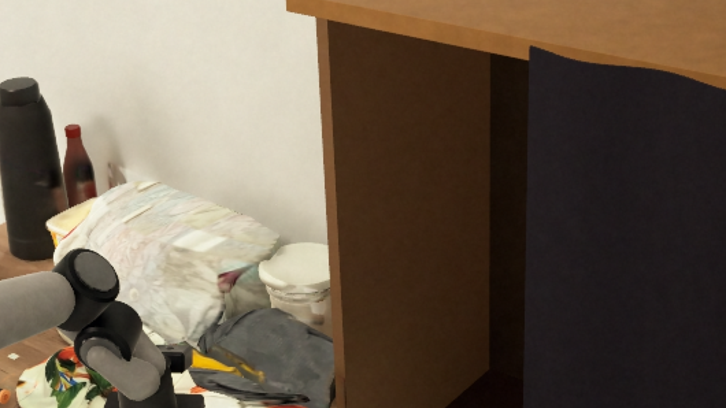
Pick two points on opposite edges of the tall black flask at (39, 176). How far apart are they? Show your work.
Actual span: about 9.9 cm
Edges: (1, 181), (62, 174)
Span in the image = sqrt((62 - 1)^2 + (181 - 174)^2) = 61 px
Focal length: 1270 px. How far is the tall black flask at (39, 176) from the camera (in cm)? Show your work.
Depth = focal length * actual span / span in the image = 1270 * 9.9 / 61 = 206.1 cm
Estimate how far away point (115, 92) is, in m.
2.149
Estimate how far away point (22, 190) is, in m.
2.065
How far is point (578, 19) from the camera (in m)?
1.130
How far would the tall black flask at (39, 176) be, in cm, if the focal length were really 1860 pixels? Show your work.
Depth = focal length * actual span / span in the image = 1860 * 9.9 / 61 = 301.9 cm
